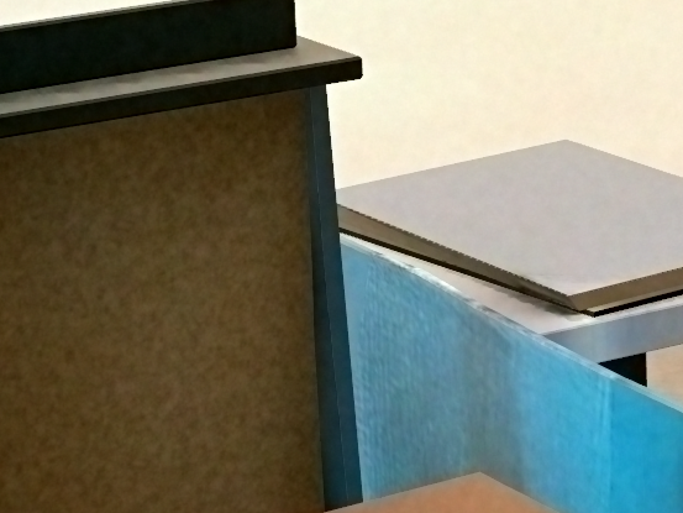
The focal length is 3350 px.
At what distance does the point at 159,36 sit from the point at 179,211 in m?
0.093

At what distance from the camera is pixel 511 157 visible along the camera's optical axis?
2257mm

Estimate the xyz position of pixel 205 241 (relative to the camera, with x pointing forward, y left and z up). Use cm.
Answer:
(173.7, 7.0, 0.8)

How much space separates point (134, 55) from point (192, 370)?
173 millimetres

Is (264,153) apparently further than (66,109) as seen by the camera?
Yes

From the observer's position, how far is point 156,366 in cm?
173.8

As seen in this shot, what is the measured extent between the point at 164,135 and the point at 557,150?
60.8 centimetres

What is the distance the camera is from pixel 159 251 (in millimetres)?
1724

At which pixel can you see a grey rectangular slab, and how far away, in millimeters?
(516, 202), 2144 millimeters

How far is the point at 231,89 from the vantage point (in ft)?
5.499

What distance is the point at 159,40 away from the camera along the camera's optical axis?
169.6cm

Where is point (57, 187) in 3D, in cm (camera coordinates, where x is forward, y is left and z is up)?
(168.8, 14.2, 3.5)

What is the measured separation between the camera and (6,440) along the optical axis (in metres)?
1.704

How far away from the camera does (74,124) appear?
5.374ft

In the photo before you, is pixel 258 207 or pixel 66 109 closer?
pixel 66 109

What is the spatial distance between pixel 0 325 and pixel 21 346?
0.017 metres

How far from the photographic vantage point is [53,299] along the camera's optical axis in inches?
66.93
